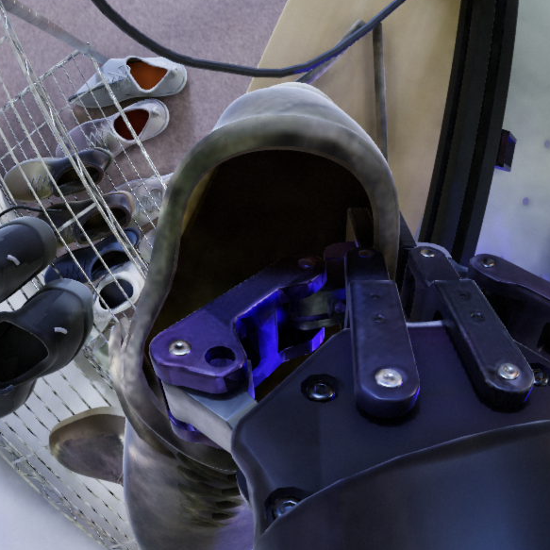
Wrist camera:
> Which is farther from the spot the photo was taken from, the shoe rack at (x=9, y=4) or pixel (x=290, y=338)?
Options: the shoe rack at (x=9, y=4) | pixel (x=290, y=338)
the shoe rack at (x=9, y=4)
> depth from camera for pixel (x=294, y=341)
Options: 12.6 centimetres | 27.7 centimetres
12.6 centimetres
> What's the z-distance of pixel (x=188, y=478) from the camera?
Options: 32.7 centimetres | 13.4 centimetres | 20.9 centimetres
13.4 centimetres
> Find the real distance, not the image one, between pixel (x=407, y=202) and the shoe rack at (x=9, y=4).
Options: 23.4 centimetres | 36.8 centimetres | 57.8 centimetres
57.8 centimetres
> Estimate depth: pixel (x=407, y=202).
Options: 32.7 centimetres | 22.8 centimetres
22.8 centimetres
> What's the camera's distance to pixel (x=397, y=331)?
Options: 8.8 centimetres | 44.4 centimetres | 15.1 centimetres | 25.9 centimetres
8.8 centimetres
